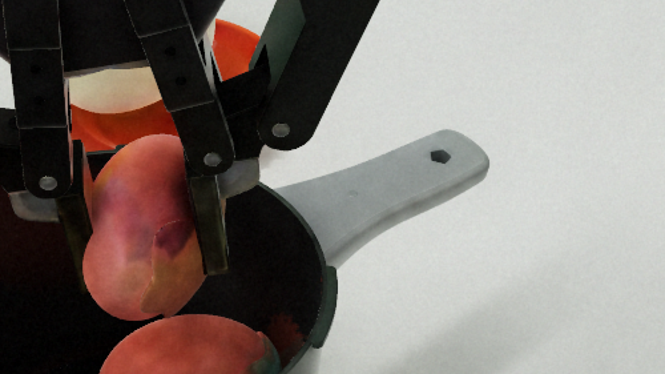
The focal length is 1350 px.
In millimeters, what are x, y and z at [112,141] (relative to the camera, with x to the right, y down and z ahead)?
(-86, -18, 524)

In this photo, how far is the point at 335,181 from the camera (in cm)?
40.8

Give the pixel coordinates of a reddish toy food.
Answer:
(158, 245)

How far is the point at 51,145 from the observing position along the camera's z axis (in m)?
0.322

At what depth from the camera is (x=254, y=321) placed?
0.424 meters

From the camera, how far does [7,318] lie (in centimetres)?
41.6

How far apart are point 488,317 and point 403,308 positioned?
0.029m

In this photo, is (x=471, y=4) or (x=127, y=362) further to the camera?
(x=471, y=4)

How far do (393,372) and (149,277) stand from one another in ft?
0.408

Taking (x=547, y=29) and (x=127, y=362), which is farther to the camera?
(x=547, y=29)

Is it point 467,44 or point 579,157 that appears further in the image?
point 467,44

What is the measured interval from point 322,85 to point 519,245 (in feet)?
0.603

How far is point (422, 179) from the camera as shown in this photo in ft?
1.355

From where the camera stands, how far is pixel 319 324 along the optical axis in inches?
13.77

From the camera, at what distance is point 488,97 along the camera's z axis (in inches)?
21.50

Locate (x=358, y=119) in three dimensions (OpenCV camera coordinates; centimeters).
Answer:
(1.0, -2.7, 53.8)

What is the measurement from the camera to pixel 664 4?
0.590 meters

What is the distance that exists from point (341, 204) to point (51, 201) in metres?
0.095
